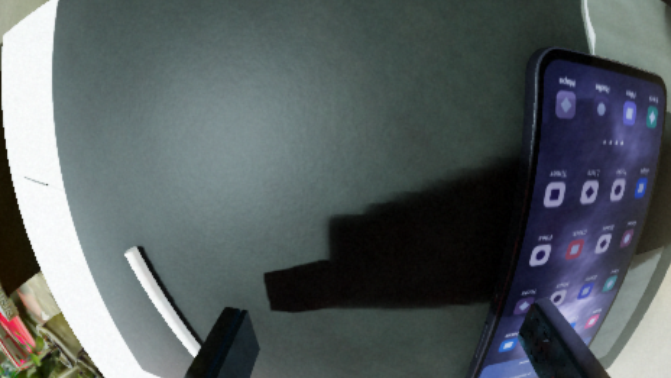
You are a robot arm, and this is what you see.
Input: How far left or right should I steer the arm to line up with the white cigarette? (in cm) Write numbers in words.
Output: left: ten centimetres
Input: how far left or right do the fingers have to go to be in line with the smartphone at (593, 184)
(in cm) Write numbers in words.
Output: right: seven centimetres
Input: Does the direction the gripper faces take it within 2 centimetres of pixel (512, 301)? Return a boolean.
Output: false
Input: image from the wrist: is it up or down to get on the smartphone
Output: up
